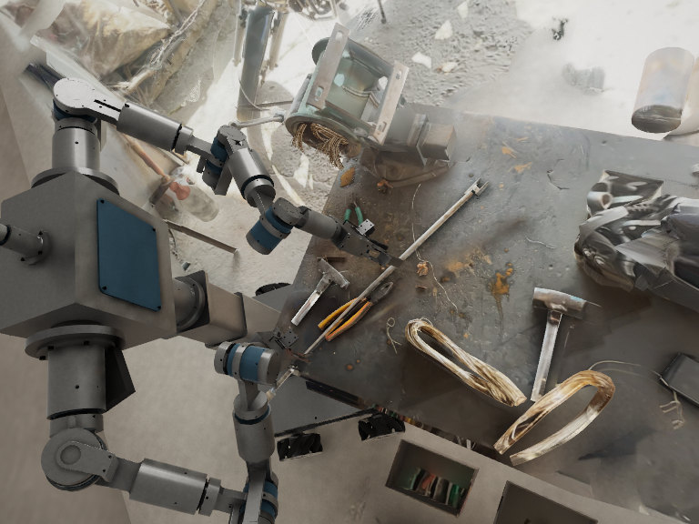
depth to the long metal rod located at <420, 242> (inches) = 51.9
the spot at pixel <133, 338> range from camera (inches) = 43.7
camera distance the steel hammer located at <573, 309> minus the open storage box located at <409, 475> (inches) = -11.9
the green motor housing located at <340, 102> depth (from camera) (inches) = 47.8
